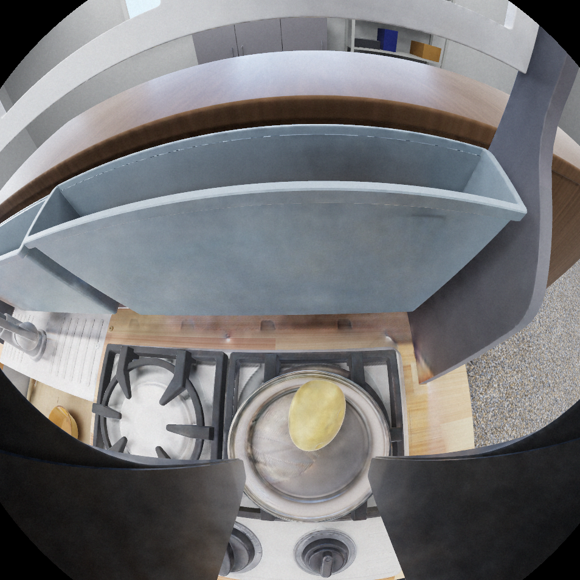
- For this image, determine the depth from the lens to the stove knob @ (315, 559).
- 103 mm
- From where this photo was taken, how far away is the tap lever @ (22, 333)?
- 173 mm
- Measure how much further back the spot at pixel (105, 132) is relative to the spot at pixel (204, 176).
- 98 mm
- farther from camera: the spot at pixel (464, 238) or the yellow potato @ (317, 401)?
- the yellow potato @ (317, 401)
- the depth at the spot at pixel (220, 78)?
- 253 mm
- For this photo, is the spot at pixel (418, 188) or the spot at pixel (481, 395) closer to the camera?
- the spot at pixel (418, 188)
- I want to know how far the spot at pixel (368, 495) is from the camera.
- 105 mm
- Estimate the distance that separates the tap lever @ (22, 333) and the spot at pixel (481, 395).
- 1097 mm
